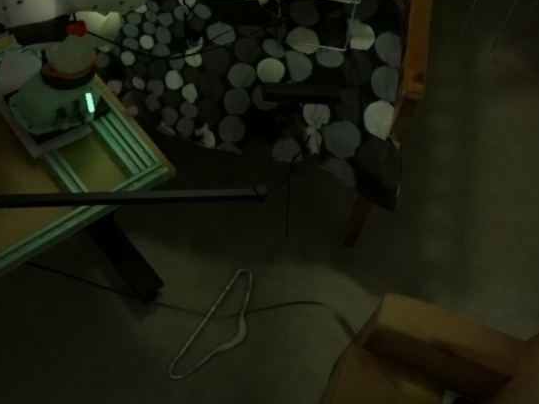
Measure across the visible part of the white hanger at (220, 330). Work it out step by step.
True span ≈ 13.8 cm
Edges: (204, 319), (237, 343)
Span in the image = √((237 - 204)² + (343 - 319)²) = 41 px
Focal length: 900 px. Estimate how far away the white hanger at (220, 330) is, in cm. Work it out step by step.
Depth = focal length · true span / span in the image = 900 · 13.8 / 41 = 302.9 cm
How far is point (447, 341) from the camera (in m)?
2.455
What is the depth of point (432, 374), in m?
2.569
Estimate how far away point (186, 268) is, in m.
3.084
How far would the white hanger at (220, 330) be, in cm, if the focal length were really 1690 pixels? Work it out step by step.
Depth = focal length · true span / span in the image = 1690 · 13.8 / 41 = 568.8 cm
